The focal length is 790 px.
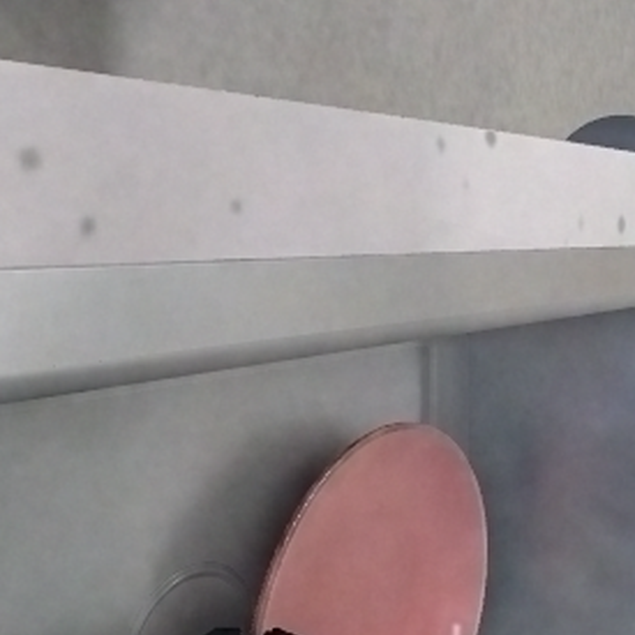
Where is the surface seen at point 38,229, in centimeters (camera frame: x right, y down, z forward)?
(-3.2, -1.0, 8.8)

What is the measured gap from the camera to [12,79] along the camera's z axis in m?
0.084

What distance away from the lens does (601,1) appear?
1.540 metres

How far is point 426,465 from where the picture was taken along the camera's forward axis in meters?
0.225

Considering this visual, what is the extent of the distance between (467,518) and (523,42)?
1.252 metres

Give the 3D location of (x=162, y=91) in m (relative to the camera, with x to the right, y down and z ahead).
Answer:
(-0.020, -0.029, 0.099)

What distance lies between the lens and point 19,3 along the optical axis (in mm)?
694

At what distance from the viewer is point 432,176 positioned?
0.143m

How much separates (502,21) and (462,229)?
49.57 inches

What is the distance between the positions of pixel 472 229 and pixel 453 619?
138mm

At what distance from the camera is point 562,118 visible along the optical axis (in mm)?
1454

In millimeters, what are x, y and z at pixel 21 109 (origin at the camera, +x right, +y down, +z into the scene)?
(-33, -23, 85)

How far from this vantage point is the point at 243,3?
0.892 m

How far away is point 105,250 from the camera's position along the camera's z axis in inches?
3.72

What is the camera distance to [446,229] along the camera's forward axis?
14.7cm
